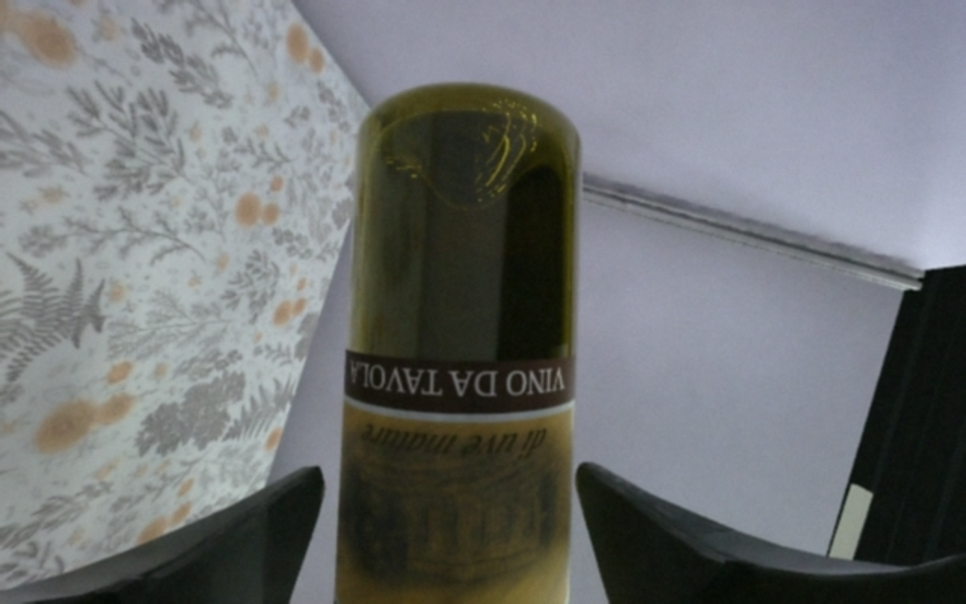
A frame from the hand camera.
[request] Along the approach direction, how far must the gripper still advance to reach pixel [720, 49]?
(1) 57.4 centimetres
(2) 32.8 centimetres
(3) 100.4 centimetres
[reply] (2)
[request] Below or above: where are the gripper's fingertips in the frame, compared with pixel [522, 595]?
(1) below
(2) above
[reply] (2)
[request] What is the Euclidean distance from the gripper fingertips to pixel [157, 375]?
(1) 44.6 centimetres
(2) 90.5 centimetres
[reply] (1)
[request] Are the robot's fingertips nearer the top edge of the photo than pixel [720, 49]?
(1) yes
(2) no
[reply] (2)
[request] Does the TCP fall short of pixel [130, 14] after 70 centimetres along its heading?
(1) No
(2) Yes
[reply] (1)
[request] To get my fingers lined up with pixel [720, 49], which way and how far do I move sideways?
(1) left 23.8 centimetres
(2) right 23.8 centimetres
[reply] (2)
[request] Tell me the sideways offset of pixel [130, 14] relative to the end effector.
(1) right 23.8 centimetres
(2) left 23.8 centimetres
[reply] (2)
